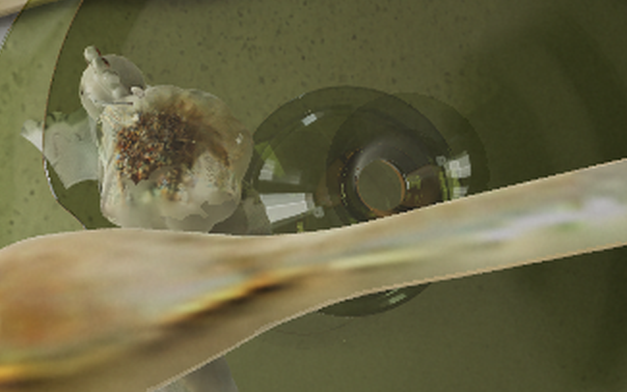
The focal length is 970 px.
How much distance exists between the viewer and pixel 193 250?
0.257 metres

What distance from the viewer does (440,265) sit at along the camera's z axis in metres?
0.265

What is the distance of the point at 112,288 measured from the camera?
9.83 inches

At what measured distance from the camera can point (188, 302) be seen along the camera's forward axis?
0.252 m

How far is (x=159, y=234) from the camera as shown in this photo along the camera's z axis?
0.259 m

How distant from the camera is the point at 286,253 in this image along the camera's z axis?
26.0 cm

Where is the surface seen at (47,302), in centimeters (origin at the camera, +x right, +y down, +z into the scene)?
(-7.0, 2.8, 24.8)

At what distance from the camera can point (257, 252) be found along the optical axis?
26.0 cm

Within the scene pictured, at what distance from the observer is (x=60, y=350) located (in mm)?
246

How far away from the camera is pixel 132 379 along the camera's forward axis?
24.9cm

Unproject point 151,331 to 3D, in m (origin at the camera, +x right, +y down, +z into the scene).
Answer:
(-0.042, 0.035, 0.249)

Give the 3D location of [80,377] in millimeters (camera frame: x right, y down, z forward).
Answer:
(-61, 47, 247)
